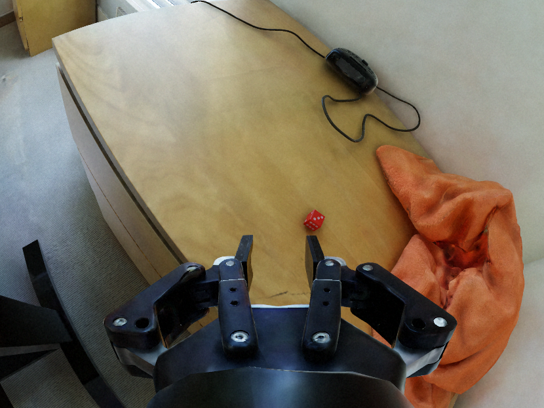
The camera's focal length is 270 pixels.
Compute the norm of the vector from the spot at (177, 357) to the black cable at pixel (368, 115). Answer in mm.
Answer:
462 mm
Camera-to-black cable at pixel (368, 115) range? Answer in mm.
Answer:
437 mm
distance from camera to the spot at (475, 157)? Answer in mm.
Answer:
434 mm
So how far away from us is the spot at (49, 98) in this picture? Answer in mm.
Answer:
952 mm
